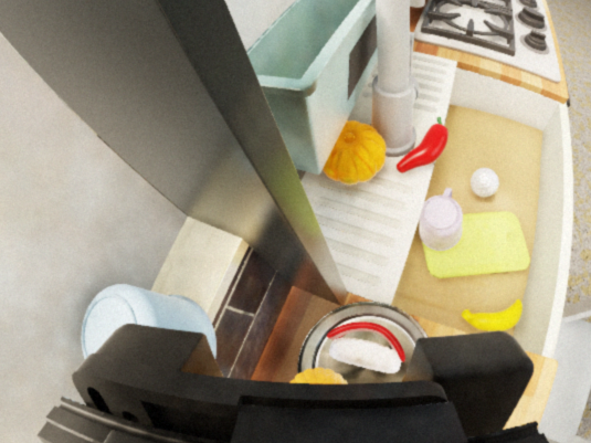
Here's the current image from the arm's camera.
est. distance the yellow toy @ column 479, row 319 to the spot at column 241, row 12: 13.1 inches.
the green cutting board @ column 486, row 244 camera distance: 11.9 inches.
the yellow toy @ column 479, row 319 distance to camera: 10.6 inches.
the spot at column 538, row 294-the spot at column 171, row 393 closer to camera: The spot at column 171, row 393.
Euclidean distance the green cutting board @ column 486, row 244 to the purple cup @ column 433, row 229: 3.1 inches.
